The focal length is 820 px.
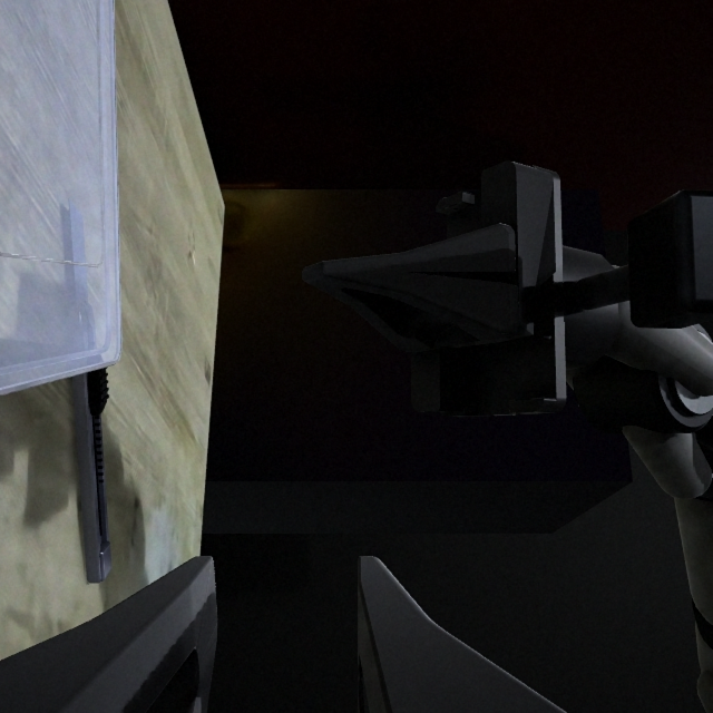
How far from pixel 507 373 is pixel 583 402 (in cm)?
8.1

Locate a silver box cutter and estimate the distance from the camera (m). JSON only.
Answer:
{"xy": [88, 433], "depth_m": 0.422}

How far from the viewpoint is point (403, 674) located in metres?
0.074

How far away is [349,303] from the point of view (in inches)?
12.98

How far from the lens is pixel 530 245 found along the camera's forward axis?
328 millimetres

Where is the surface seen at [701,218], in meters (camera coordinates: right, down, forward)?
(0.114, -0.045, 0.270)

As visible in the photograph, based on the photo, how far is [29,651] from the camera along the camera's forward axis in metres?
0.080

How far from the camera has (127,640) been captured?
8.4 cm

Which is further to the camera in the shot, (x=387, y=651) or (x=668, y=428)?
(x=668, y=428)

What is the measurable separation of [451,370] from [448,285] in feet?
0.194

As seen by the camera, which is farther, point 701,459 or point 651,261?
point 701,459

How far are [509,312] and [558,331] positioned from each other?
0.097 ft

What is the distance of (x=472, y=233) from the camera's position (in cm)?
31.4

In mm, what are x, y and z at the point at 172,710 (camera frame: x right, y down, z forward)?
(-25, 47, 109)

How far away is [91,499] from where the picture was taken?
0.429 metres

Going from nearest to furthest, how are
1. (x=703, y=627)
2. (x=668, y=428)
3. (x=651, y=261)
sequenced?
(x=651, y=261), (x=668, y=428), (x=703, y=627)

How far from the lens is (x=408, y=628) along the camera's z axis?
0.287 ft

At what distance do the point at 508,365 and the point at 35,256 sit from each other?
8.36 inches
